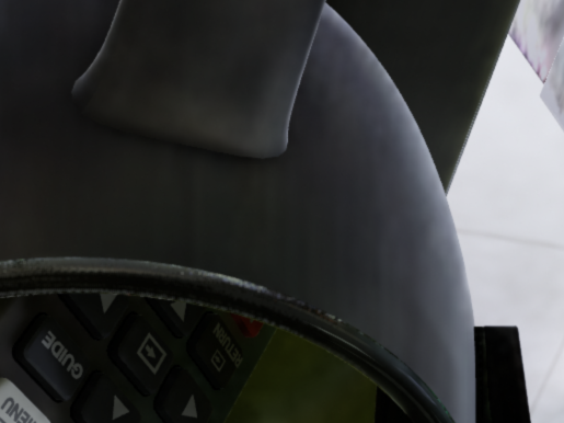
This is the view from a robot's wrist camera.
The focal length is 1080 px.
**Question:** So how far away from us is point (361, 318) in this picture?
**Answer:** The distance from the camera to point (361, 318) is 10.6 centimeters.

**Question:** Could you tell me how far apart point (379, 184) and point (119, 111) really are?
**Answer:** From point (379, 184) to point (119, 111) it is 3.1 centimeters.

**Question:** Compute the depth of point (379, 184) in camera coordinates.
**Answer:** The depth at point (379, 184) is 12.4 centimeters.

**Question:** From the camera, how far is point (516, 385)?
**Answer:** In camera coordinates, point (516, 385) has a depth of 12.7 centimeters.

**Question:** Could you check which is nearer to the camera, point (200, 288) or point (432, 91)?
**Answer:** In this photo, of point (200, 288) and point (432, 91), the one closer to the camera is point (200, 288).

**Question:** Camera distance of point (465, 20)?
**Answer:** By my estimate, point (465, 20) is 21.1 centimeters from the camera.

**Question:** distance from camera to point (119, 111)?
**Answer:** The depth of point (119, 111) is 10.9 centimeters.

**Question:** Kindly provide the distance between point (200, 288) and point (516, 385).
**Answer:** Going straight from point (200, 288) to point (516, 385) covers 4.7 centimeters.

